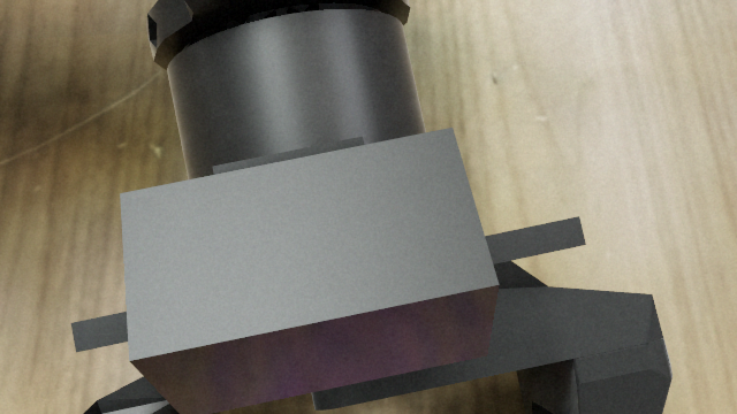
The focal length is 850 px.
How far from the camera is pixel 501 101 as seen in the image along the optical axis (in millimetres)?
288

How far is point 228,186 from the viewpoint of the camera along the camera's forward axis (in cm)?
10.4

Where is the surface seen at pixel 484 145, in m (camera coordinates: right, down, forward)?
(0.038, -0.020, 0.281)

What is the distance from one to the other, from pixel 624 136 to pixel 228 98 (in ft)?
0.501

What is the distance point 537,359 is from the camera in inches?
6.55

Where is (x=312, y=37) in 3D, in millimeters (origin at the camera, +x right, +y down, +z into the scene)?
(-12, -35, 176)

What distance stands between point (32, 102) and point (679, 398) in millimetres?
232

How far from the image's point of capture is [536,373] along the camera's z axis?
0.671 ft

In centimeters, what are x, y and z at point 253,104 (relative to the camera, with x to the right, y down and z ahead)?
(-2.4, -2.1, 17.5)

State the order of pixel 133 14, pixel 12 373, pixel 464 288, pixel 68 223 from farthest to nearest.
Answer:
1. pixel 133 14
2. pixel 68 223
3. pixel 12 373
4. pixel 464 288

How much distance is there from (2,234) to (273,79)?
0.145 metres

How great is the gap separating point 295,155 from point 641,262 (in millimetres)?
176

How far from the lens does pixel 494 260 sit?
6.60 inches

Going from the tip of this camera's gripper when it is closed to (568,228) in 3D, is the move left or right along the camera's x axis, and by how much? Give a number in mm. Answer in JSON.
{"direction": "right", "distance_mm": 36}

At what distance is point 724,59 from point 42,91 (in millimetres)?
238

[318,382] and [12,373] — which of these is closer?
[318,382]

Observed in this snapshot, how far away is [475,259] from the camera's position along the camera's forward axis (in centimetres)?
9.7

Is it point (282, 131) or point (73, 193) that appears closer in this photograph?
point (282, 131)

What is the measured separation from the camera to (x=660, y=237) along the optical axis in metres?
0.262

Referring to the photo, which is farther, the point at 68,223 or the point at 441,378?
the point at 68,223

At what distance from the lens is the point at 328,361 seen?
106mm

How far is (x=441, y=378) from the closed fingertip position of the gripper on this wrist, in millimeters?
64

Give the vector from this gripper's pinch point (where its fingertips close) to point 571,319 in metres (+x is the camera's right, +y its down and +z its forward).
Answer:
(0.037, -0.030, 0.064)

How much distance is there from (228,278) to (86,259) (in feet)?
0.612

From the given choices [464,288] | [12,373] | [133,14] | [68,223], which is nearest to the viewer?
[464,288]

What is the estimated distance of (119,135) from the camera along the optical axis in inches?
11.42
